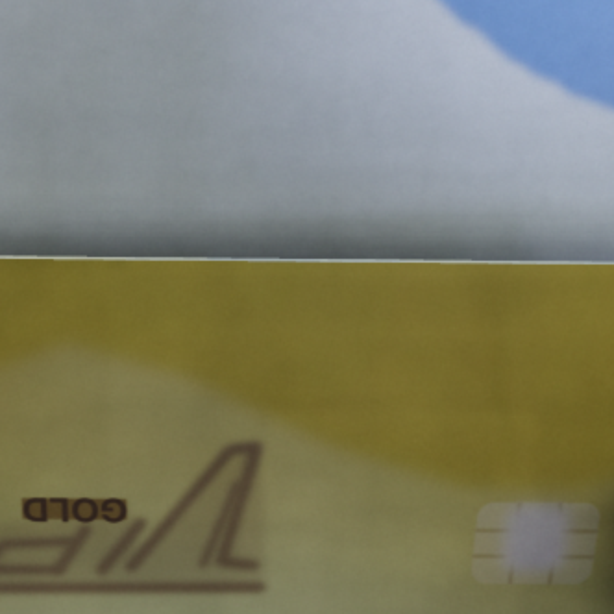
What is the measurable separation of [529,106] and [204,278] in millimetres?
40

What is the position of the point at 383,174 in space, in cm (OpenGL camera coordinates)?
(0.7, 1.3, -12.6)

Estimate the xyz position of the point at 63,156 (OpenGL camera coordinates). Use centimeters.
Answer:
(-2.4, 1.5, -12.2)

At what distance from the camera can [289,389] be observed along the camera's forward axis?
0.357ft

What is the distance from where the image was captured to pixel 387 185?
0.126m

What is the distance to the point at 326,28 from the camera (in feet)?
0.396

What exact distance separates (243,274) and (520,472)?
0.031 meters

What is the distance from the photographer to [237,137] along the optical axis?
12.3 cm

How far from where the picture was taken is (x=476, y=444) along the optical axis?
112mm

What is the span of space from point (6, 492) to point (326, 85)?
0.161 feet

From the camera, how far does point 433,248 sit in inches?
5.07

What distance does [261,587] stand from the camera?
4.52 inches

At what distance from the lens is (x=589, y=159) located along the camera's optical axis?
0.127 metres

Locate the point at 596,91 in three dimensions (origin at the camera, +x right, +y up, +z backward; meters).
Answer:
(0.028, 0.021, -0.125)

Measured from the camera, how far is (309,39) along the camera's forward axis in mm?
121
